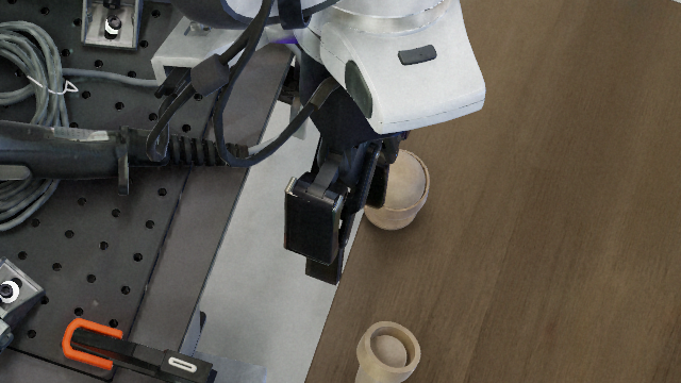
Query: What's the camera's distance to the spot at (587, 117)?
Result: Depth: 1.52 meters.
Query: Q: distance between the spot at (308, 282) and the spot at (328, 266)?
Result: I get 0.96 meters.
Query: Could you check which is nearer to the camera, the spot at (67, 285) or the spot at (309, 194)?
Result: The spot at (309, 194), by the look of it.
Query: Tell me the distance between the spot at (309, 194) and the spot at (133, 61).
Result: About 0.36 meters apart.
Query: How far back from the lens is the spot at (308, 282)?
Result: About 2.19 meters.
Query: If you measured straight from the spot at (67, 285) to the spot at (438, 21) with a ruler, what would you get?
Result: Approximately 0.43 meters.
